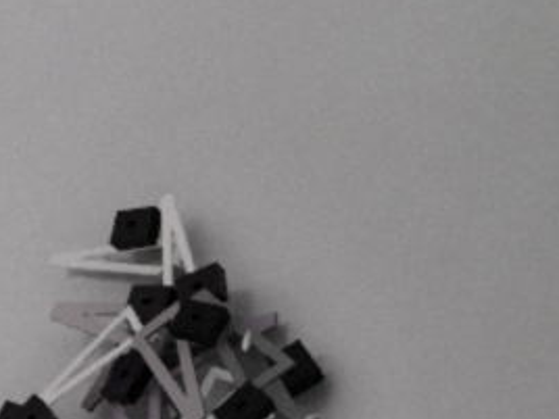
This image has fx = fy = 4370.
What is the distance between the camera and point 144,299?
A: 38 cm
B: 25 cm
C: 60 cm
C
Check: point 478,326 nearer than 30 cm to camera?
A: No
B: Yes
A
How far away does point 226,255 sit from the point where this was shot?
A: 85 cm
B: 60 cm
B
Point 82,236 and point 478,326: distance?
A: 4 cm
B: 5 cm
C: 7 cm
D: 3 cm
C
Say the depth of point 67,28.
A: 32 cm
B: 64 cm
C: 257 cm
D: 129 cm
B
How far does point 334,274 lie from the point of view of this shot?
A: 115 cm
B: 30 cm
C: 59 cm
C
